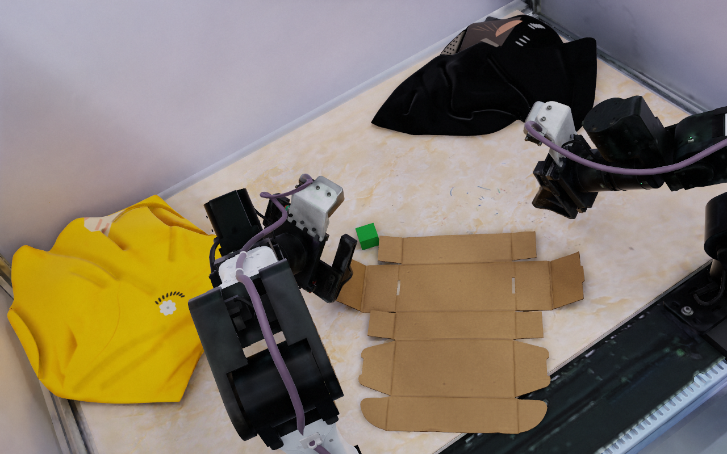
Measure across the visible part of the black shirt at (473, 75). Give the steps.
Physical span ~ 35.6 cm
Edge pixels: (406, 78), (596, 71)
Span in pixels = sqrt((596 - 406)**2 + (78 - 71)**2) = 190 px
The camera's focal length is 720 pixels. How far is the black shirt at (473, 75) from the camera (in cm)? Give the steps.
Depth = focal length * physical span / span in pixels = 720 * 35.6 / 190 = 134.9 cm
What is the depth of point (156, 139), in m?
1.308
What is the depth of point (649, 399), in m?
0.938
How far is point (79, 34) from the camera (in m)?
1.121
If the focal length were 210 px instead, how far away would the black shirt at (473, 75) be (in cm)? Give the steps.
Depth = focal length * physical span / span in pixels = 210 * 35.6 / 190 = 39.3 cm
